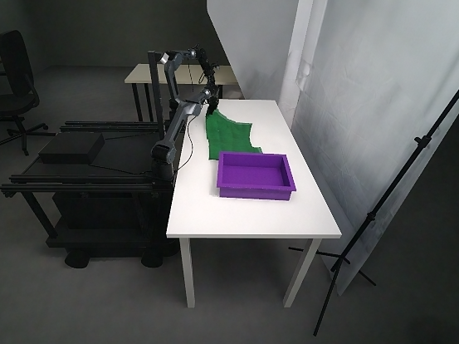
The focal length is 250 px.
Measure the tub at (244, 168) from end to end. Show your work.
Real size ≈ 34.7 cm
Opposite edges: (217, 174), (292, 177)
Apparent size = √((292 − 217)² + (177 − 174)²) = 75 px
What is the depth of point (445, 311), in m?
1.49
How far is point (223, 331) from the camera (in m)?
1.38
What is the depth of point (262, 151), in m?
1.44
